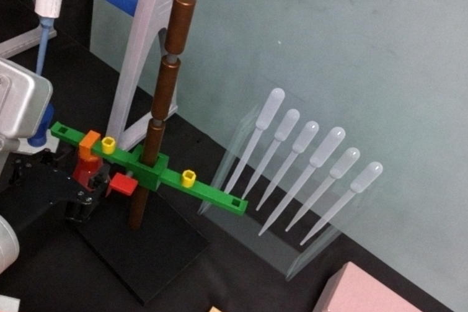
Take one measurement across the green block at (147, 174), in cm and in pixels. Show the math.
True size ≈ 17.5 cm
Opposite edges: (90, 151), (242, 214)
Size in the image = √((242 − 90)² + (214 − 151)²) = 165 px
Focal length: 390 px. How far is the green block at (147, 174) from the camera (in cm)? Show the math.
Depth = focal length × true size ÷ size in the image = 390 × 17.5 ÷ 165 = 41.4 cm
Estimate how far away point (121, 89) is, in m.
0.50
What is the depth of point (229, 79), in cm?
93.2
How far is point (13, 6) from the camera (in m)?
0.76
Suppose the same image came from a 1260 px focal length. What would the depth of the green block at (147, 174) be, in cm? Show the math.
Depth = focal length × true size ÷ size in the image = 1260 × 17.5 ÷ 165 = 133.6 cm
